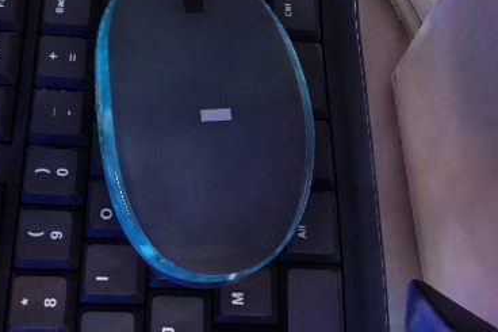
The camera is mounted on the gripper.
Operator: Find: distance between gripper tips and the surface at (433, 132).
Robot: About 17.0 centimetres straight-line.
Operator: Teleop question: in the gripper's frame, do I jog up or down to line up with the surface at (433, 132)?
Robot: The gripper should go down.
